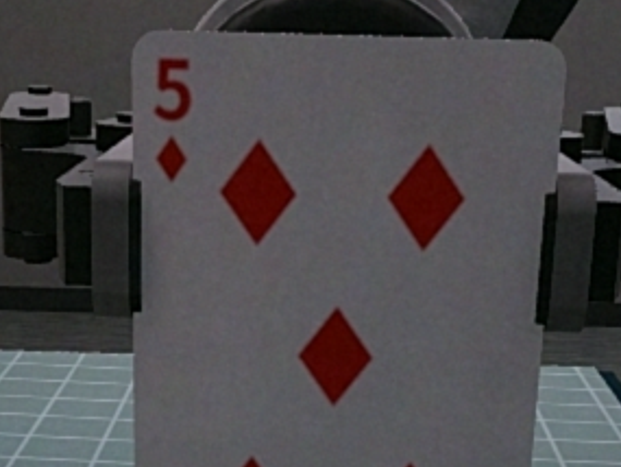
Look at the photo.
**how far apart the playing card at (349, 430) and the spot at pixel (508, 260)
I need it in inches.**
1.2 in

**depth from camera for the playing card at (349, 430)
I need it in inches.**
6.5 in

**The spot at pixel (214, 110) is how far from the camera, in inches?**
6.2 in

**the depth at the spot at pixel (486, 450), in inches?**
6.6 in

**How far into the scene is the spot at pixel (205, 361), counting from the camera, in inches?**
6.5 in

